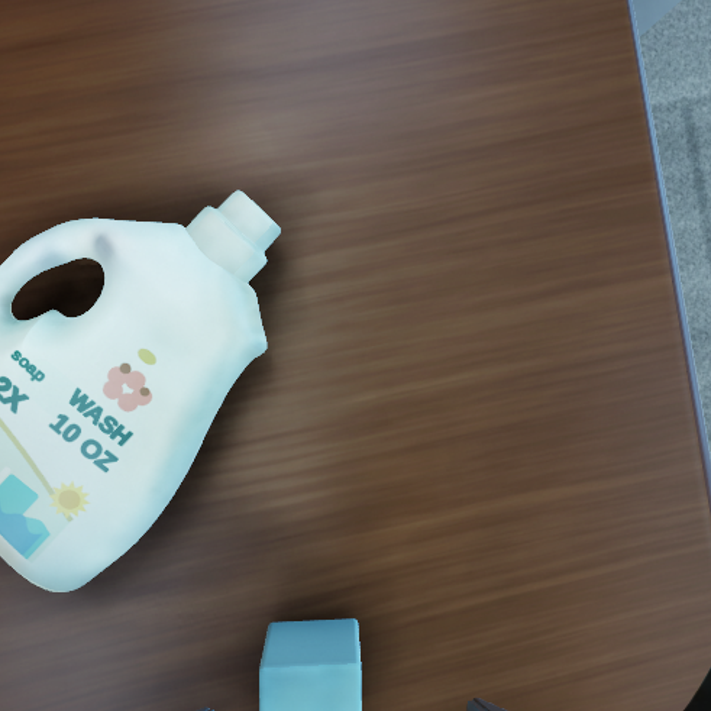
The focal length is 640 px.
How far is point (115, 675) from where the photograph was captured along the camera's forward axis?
0.177 metres

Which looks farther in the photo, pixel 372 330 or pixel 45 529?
pixel 372 330

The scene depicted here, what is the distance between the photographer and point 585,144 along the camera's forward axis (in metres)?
0.169

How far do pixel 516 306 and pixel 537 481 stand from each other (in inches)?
1.91

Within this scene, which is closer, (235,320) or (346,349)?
(235,320)

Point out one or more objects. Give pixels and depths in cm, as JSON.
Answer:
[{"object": "white detergent bottle", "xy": [38, 484], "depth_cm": 14.1}]

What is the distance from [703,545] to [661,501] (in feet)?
0.059

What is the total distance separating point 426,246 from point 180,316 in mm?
67

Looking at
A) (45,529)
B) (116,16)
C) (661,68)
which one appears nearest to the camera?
(45,529)

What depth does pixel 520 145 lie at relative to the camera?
168mm

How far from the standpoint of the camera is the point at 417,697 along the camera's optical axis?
0.180 metres

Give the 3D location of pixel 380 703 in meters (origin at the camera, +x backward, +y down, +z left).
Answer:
(-0.180, 0.095, -0.007)

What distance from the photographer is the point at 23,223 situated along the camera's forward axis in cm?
16.6

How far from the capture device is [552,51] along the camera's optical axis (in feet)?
0.547

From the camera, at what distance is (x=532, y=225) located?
17.0cm

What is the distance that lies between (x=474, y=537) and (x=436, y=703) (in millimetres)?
47

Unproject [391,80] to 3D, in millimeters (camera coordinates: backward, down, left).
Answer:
(-166, -72, -10)

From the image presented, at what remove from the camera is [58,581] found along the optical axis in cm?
14.8
